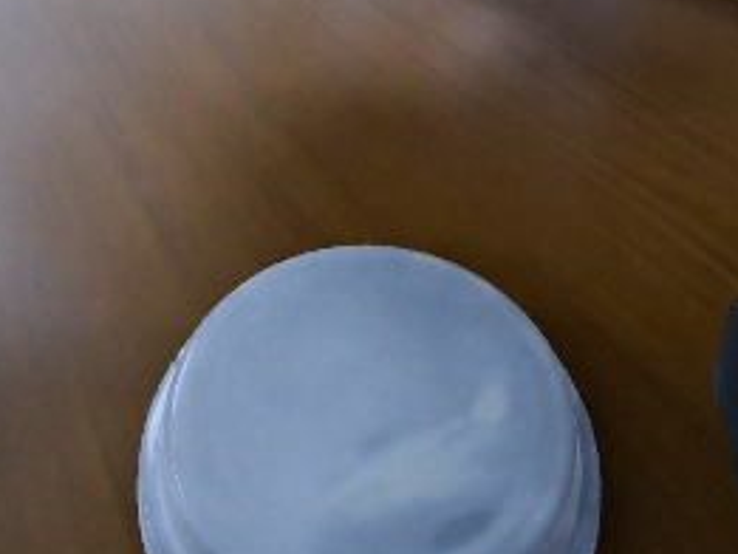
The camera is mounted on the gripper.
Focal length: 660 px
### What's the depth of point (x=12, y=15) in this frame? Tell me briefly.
Depth: 23.0 cm.

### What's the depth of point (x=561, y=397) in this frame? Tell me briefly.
Depth: 11.3 cm.

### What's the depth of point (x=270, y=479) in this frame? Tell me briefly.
Depth: 10.4 cm.

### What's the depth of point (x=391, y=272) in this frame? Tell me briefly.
Depth: 13.0 cm.

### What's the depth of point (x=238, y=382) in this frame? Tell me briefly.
Depth: 11.4 cm.

